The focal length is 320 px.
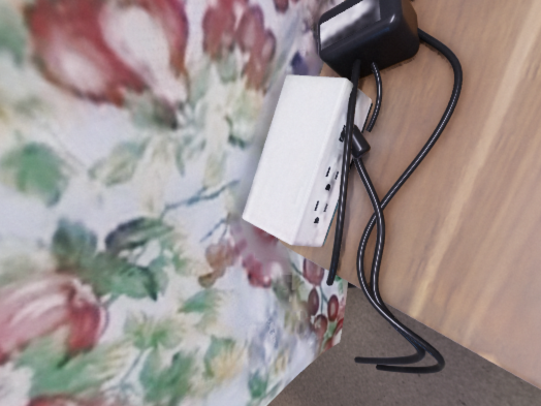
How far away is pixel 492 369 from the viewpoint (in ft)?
2.782

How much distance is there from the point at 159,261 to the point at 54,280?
0.227 ft

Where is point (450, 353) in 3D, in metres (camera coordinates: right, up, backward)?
(0.569, -0.474, -0.932)

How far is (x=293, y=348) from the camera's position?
36.8 centimetres

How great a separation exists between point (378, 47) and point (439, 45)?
4.7 centimetres

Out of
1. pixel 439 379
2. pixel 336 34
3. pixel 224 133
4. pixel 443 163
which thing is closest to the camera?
pixel 443 163

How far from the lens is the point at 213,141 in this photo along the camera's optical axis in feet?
0.927

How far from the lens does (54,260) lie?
22.3 centimetres

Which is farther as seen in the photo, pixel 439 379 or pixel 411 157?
pixel 439 379

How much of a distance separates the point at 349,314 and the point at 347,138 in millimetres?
1092

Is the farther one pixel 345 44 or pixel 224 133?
pixel 224 133

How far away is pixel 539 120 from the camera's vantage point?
0.629 ft

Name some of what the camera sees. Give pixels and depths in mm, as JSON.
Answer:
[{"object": "white box", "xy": [311, 114], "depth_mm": 267}, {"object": "black power adapter", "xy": [355, 35], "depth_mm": 243}]

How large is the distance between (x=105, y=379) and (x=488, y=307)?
26.5 centimetres

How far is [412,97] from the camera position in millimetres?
255

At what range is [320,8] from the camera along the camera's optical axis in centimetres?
31.0

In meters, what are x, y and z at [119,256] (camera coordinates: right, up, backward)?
(-0.108, -0.040, -0.251)

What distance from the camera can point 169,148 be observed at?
0.853ft
